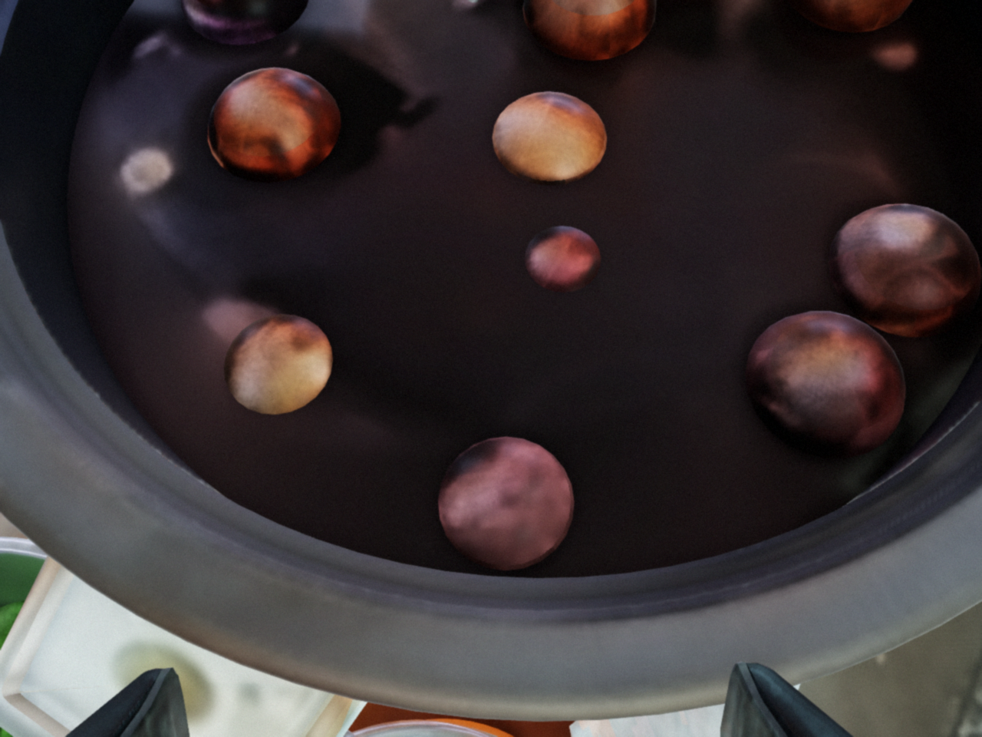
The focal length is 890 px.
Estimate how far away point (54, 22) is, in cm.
28.8
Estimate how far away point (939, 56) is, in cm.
30.7
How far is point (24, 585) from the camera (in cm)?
37.4
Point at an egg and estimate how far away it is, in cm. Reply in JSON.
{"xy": [575, 140], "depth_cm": 28.8}
